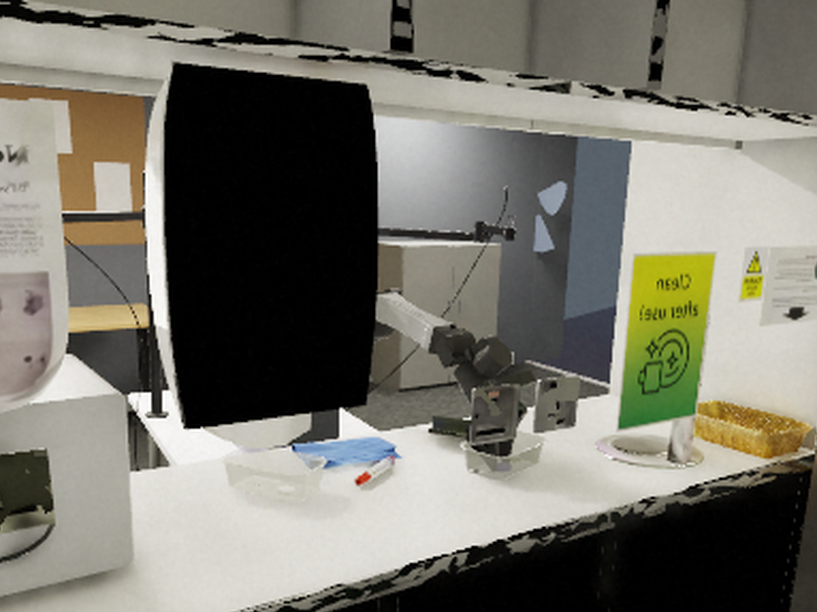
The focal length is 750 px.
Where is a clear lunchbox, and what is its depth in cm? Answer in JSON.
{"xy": [299, 480], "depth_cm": 127.2}
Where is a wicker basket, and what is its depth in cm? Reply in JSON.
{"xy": [717, 416], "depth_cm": 177.9}
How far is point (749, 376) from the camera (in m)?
1.73
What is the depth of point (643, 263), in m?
1.20
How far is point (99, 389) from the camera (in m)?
0.99
